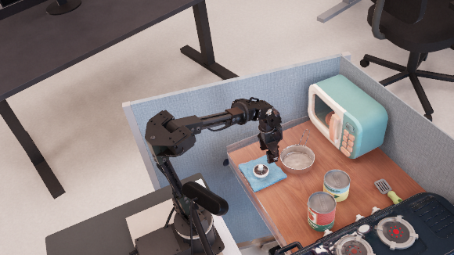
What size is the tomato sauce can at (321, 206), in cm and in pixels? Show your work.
Physical size ≈ 9.8 cm
Edges: (321, 191), (321, 231)
Apparent size = 231 − 191 = 40 px
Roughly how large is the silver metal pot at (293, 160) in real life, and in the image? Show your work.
Physical size ≈ 10.0 cm
Edges: (283, 166), (312, 151)
Apparent size = √((312 − 283)² + (166 − 151)²) = 33 px
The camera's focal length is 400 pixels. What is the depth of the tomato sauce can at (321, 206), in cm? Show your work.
Distance = focal length × physical size ÷ apparent size = 400 × 9.8 ÷ 40 = 98.0 cm
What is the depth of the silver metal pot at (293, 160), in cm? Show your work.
Distance = focal length × physical size ÷ apparent size = 400 × 10.0 ÷ 33 = 121.2 cm
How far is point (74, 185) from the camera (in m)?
2.230
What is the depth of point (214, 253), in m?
0.978
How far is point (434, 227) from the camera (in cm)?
92.4
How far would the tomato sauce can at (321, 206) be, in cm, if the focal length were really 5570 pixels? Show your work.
Distance = focal length × physical size ÷ apparent size = 5570 × 9.8 ÷ 40 = 1364.7 cm
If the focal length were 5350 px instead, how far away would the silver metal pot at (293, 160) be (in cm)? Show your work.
Distance = focal length × physical size ÷ apparent size = 5350 × 10.0 ÷ 33 = 1621.2 cm
